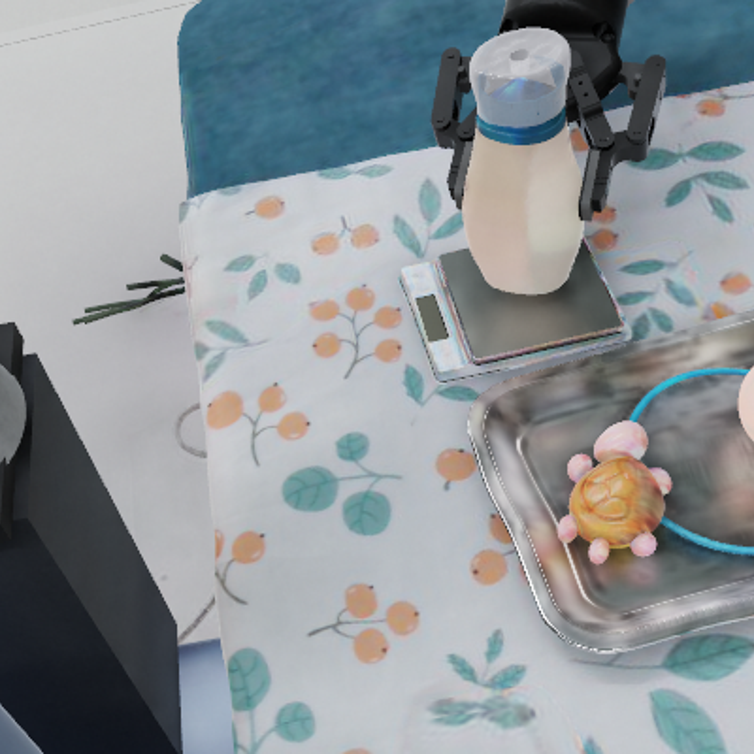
Ignore everything else; how wide is the mayonnaise bottle at x=538, y=240? 68 millimeters
Estimate how far from the lens the mayonnaise bottle at x=538, y=240 is. 681 millimeters
